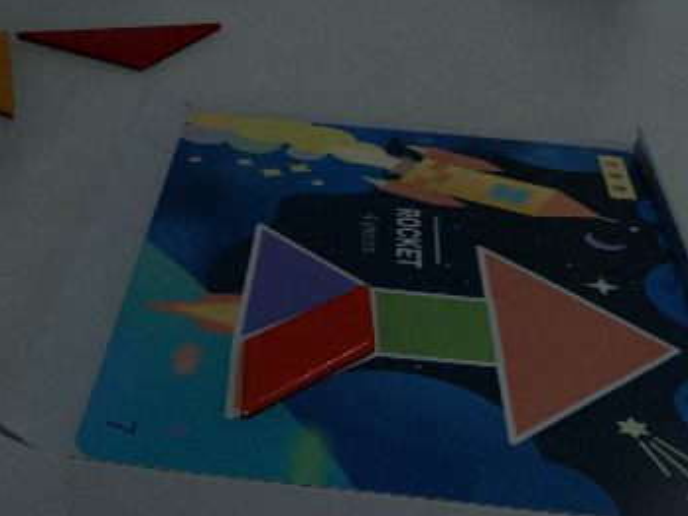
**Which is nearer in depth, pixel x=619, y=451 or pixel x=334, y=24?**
Pixel x=619, y=451

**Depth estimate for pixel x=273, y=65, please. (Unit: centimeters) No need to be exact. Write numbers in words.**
Fifty-three centimetres

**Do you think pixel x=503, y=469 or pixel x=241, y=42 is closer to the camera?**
Pixel x=503, y=469

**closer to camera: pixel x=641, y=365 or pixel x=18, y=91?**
Pixel x=641, y=365

